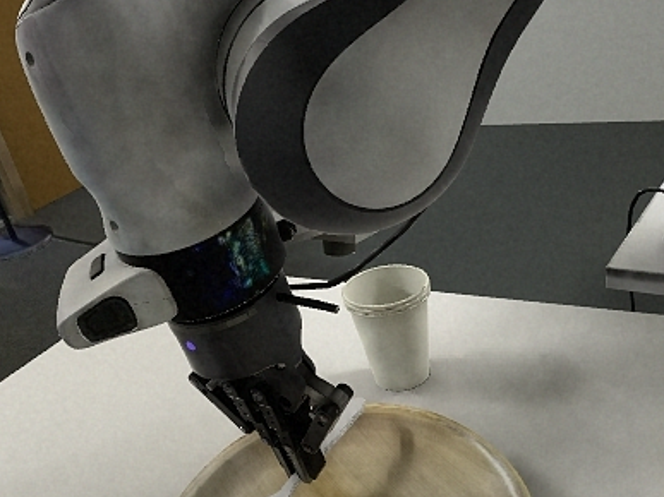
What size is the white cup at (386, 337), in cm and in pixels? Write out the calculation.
True span ≈ 11.6 cm
Endpoints: (386, 265), (386, 390)
Apparent span = 390 - 265 = 125 px
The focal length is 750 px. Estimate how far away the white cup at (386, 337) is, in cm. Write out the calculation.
Depth = focal length · true span / apparent span = 750 · 11.6 / 125 = 69.6 cm
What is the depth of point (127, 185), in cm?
35.5
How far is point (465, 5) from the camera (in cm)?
28.2
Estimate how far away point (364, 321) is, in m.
0.649
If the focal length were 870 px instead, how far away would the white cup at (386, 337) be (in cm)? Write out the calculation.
Depth = focal length · true span / apparent span = 870 · 11.6 / 125 = 80.7 cm
